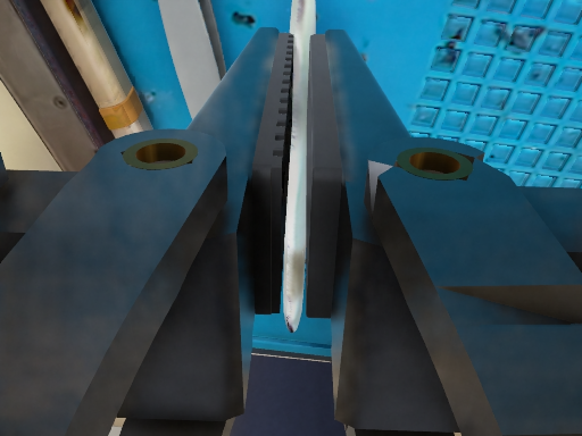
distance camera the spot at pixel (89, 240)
Its depth is about 32 mm.
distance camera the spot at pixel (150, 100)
Its depth is about 140 mm.
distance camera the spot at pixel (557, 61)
Its depth is about 129 mm.
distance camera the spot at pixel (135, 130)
Its depth is about 134 mm.
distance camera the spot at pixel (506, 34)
Its depth is about 125 mm.
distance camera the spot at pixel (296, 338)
Its depth is about 209 mm.
